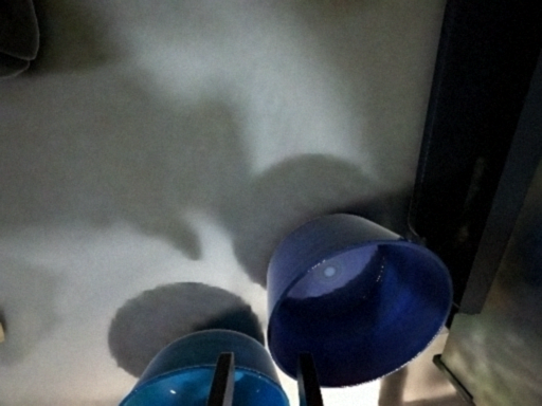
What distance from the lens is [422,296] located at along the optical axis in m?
0.126

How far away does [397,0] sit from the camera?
0.103m

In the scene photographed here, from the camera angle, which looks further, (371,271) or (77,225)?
(371,271)

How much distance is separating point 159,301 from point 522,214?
231 mm

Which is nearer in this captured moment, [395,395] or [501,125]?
[501,125]

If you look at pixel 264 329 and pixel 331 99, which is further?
pixel 264 329

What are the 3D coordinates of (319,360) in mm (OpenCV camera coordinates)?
(34, 109, 134)

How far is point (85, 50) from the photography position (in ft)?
0.310

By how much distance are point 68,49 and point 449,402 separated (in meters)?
0.491

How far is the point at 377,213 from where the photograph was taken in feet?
0.473

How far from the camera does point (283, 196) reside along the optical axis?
0.131m

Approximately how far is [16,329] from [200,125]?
199 millimetres

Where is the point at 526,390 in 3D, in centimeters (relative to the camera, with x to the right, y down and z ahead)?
(14.1, 10.4, 10.7)

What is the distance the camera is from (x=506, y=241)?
10.9 cm

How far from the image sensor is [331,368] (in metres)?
0.132

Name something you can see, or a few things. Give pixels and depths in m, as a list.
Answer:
- dark blue cup (375, 311): 0.154 m

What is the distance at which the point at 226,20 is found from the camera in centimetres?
9.7

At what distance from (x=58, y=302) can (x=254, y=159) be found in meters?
0.171
